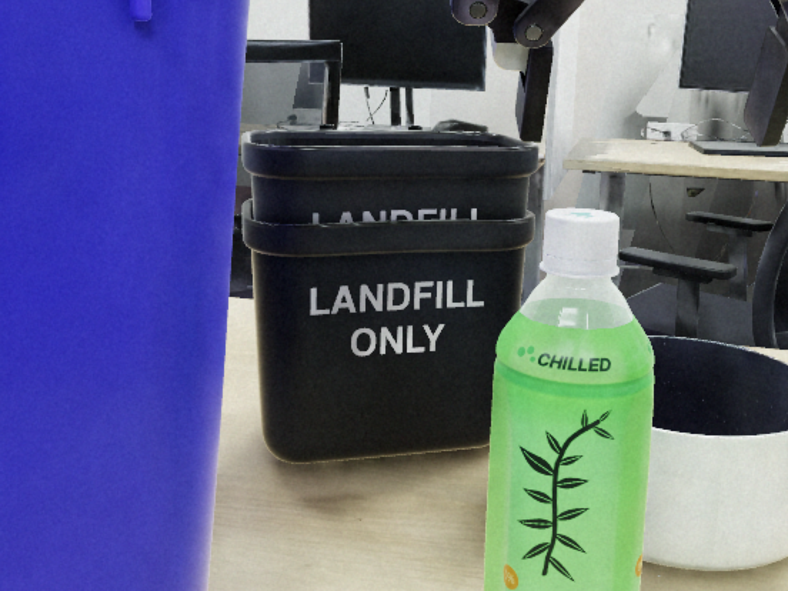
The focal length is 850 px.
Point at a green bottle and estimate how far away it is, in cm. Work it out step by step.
Location: (601, 403)
Opposite edges: (489, 459), (649, 467)
Span in pixels = sqrt((649 - 489)**2 + (467 - 459)**2) = 160 px
Actual span ~ 6.6 cm
Distance from the camera = focal length * actual span / span in pixels = 850 * 6.6 / 160 = 35.1 cm
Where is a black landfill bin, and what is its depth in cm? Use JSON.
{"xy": [421, 370], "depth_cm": 54.7}
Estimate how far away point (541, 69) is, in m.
0.274
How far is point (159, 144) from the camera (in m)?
0.275
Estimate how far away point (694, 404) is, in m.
0.592
